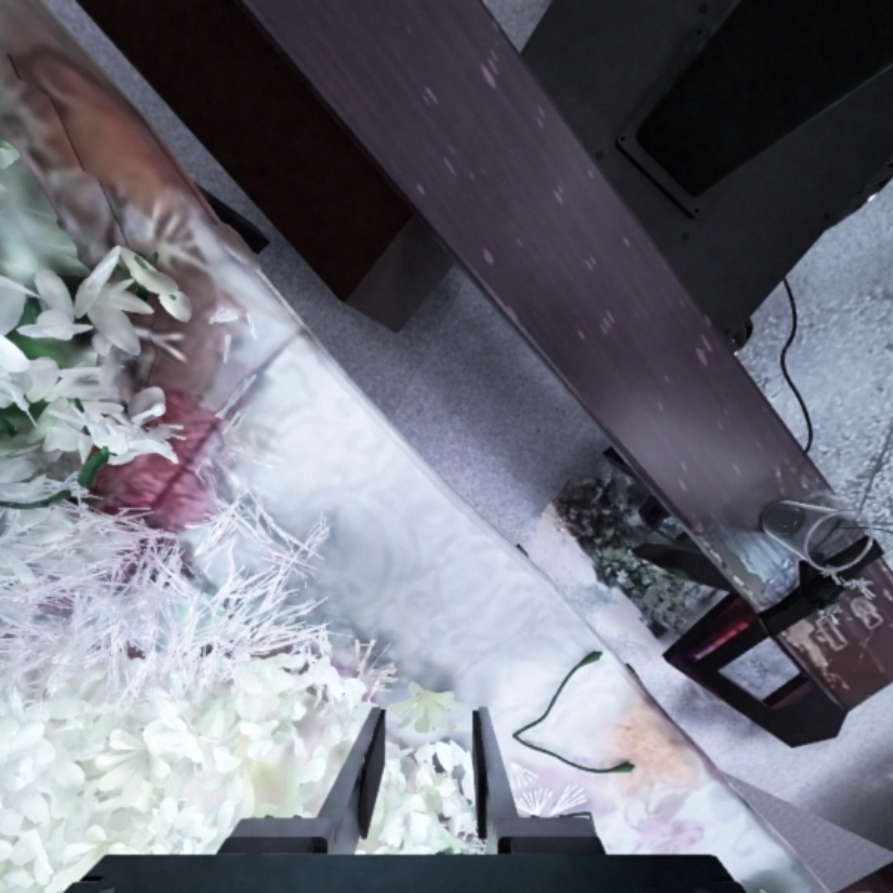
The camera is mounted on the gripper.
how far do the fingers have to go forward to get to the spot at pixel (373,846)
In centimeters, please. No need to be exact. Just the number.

2

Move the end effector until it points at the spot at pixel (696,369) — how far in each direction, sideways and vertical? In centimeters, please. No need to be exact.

right by 28; up by 25

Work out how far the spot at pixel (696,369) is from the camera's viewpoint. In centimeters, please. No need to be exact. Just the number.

43

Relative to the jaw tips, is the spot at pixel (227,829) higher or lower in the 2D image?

lower

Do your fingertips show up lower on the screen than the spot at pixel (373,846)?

no

